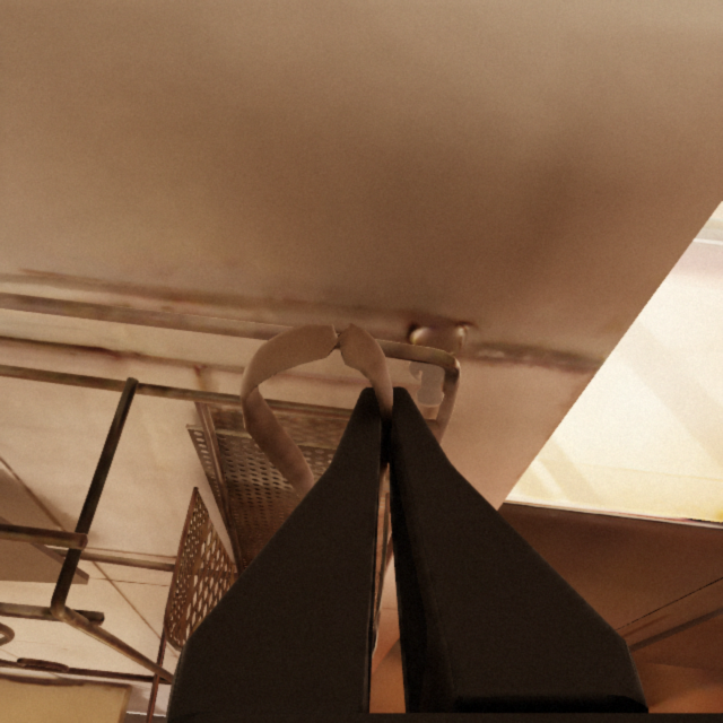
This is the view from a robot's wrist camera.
Input: Does the surface at x=478, y=695 lie farther from the camera than the wire wall rack near x=93, y=628?
Output: no
Input: Does the surface at x=318, y=526 lie farther from the camera than the surface at x=440, y=357?
Output: no
Input: Does the surface at x=288, y=446 lie farther from the camera than the surface at x=281, y=577?
Output: yes
